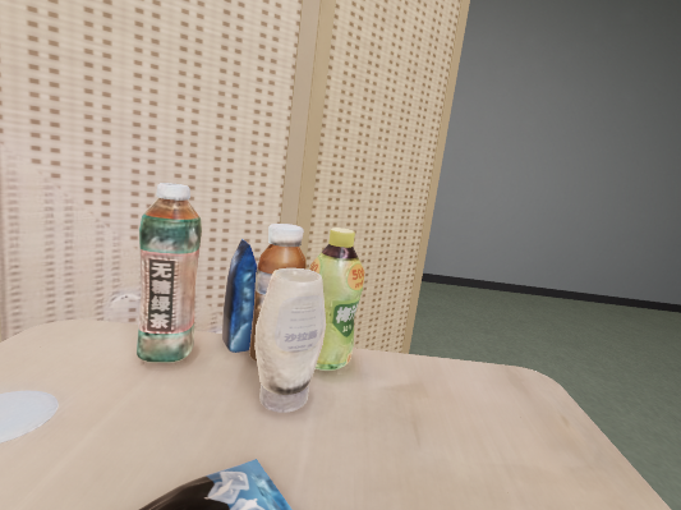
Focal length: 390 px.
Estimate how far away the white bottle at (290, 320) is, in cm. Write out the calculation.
Actual size: about 12.8 cm
Opposite edges: (286, 394), (294, 268)
Size in pixels = sqrt((294 - 286)^2 + (394 - 268)^2) = 126 px
Distance from the camera = focal length * actual size / size in pixels = 390 * 12.8 / 126 = 39.6 cm
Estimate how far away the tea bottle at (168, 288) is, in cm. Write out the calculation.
Actual size: about 18.8 cm
Opposite edges: (167, 362), (171, 199)
Size in pixels = sqrt((171 - 167)^2 + (362 - 199)^2) = 163 px
Distance from the camera = focal length * actual size / size in pixels = 390 * 18.8 / 163 = 45.0 cm
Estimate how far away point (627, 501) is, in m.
0.35
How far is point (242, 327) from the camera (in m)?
0.49
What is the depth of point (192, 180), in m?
0.70
